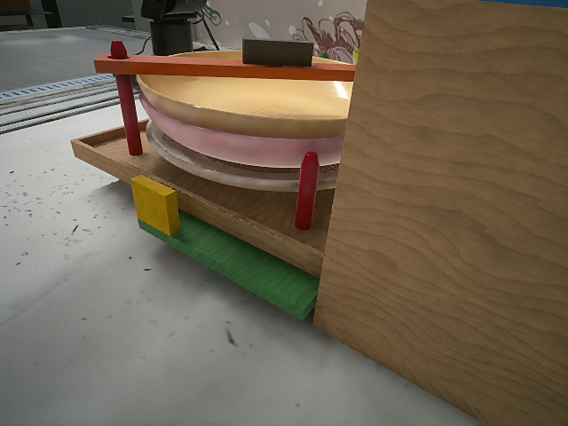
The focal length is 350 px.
point (479, 138) range from camera: 10.4 cm
point (470, 333) range from camera: 13.4 cm
the pink plate located at (295, 150) range from camera: 19.4 cm
the orange bar located at (286, 54) range from camera: 25.2 cm
point (194, 364) range from camera: 16.4 cm
point (3, 161) range from camera: 31.7 cm
farther from camera (point (481, 209) vs point (554, 13)): point (481, 209)
